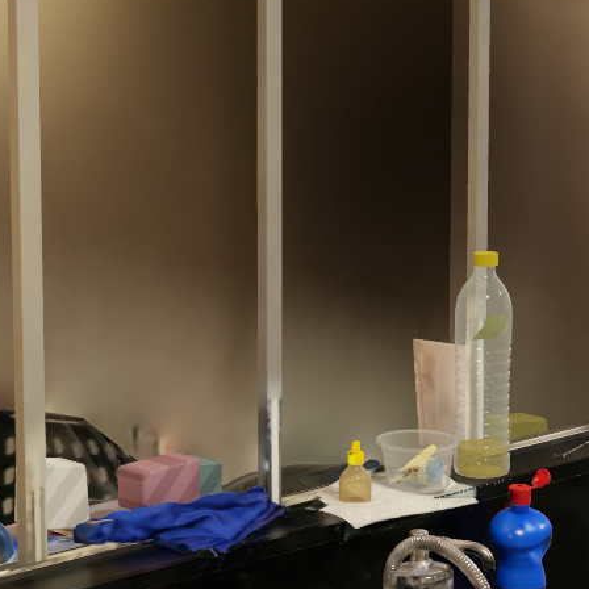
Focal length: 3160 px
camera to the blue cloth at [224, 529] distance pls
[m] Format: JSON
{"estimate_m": 3.65}
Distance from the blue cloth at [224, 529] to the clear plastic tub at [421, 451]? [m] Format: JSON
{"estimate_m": 0.30}
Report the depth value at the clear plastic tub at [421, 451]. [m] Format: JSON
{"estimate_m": 3.81}
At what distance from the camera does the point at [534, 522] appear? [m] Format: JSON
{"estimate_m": 3.86}
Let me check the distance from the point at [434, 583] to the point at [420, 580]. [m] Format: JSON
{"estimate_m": 0.02}
